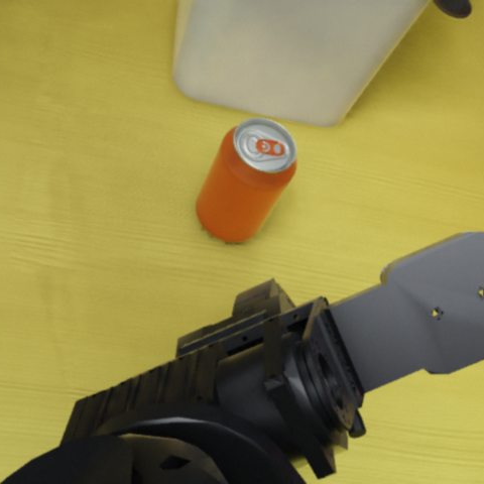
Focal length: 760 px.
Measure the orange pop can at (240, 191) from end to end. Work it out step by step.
Physical size ≈ 11.9 cm
Edge pixels: (217, 238), (275, 122)
Size in pixels = √((275 − 217)² + (238 − 122)²) = 130 px
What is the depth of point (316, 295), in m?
0.70
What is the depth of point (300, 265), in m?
0.71
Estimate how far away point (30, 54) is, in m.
0.73
